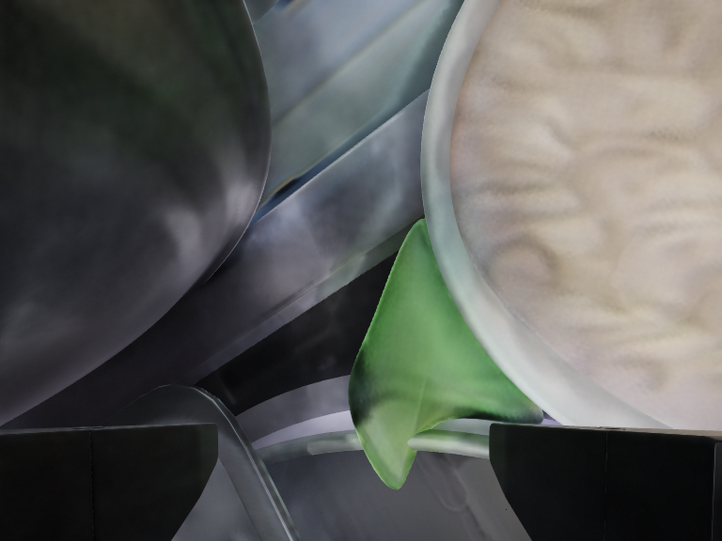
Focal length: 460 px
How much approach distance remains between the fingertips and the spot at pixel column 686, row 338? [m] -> 0.037 m.
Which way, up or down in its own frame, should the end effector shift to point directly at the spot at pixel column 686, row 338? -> Up.
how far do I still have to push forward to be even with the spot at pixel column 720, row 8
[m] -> 0.037 m.
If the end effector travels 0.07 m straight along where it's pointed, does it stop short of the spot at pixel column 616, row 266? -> No.
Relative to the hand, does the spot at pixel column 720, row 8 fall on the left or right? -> Right.
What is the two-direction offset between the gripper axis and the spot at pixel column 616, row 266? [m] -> 0.096 m right and 0.045 m up.
